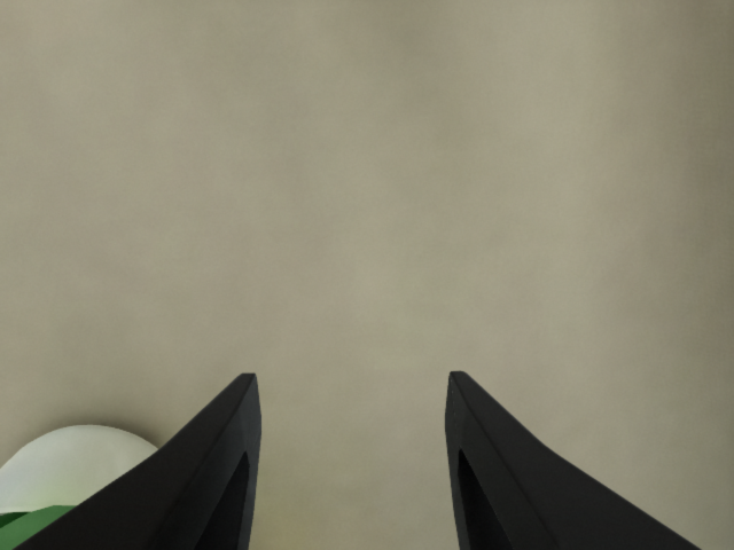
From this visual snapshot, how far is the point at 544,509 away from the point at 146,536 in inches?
1.67

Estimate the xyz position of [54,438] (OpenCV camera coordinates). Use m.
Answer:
(-0.174, 0.091, 0.328)

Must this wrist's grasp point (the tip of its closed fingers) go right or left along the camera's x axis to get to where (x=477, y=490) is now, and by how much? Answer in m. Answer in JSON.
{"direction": "right", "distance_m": 0.022}

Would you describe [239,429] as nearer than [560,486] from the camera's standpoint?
No

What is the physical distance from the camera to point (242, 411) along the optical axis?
98mm

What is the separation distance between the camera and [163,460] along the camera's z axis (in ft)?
0.251

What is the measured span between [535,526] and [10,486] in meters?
0.302

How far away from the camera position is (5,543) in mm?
230

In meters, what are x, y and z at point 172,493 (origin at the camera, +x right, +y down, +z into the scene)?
(-0.023, 0.025, 0.069)

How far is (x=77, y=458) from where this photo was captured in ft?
1.011

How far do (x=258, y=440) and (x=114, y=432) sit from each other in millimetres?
264

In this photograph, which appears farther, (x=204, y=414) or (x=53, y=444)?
(x=53, y=444)

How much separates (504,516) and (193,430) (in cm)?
4.5

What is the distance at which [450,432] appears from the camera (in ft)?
0.369

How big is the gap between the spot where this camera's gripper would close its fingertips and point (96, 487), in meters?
0.236

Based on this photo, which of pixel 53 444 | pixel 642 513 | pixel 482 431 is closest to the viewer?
pixel 642 513

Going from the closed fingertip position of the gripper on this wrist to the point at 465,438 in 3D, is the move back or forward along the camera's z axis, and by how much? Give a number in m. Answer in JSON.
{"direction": "back", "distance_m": 0.019}

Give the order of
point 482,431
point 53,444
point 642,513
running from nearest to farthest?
point 642,513, point 482,431, point 53,444

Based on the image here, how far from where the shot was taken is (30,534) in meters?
0.241

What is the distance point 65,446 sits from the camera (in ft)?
1.043

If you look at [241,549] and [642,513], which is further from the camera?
[241,549]

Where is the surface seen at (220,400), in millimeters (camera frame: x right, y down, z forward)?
(-24, 21, 97)

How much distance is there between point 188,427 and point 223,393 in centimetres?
1.4

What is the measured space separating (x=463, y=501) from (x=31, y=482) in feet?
0.875

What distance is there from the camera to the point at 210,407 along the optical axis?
9.4 centimetres

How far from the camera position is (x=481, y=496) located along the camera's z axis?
101 millimetres

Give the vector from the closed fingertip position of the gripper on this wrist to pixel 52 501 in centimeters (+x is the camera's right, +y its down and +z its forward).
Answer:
(-14.5, 8.2, 16.1)
